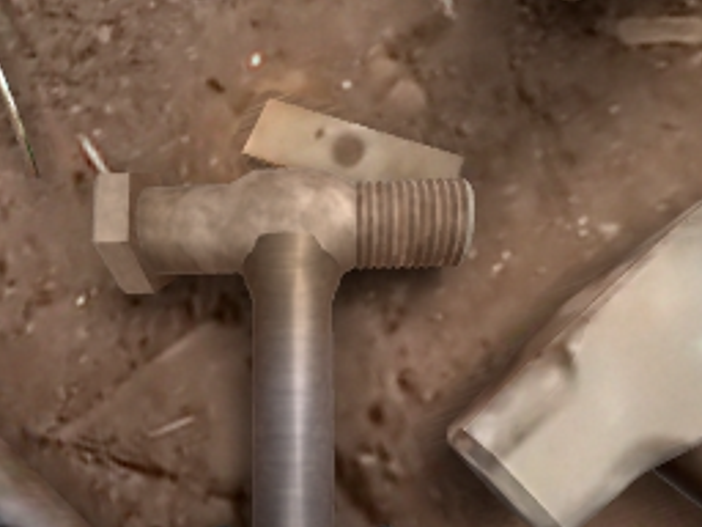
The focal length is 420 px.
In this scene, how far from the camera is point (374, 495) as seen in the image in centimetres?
12.1

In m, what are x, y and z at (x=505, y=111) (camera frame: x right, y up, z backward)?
(0.052, 0.045, -0.169)

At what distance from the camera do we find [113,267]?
120mm

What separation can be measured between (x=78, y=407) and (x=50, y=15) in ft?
0.505

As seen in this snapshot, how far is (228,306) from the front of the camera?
0.144 m

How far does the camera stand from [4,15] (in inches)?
7.39

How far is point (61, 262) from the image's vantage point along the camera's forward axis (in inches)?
5.92

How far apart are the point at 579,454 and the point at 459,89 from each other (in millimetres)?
130

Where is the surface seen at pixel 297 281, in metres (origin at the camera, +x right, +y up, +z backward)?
(-0.016, -0.009, -0.116)

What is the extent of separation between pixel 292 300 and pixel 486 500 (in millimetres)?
88

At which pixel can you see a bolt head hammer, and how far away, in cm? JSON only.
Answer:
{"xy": [234, 231], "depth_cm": 12.1}

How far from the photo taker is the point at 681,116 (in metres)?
0.167

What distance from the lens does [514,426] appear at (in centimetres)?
9.4

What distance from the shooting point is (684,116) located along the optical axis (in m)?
0.167
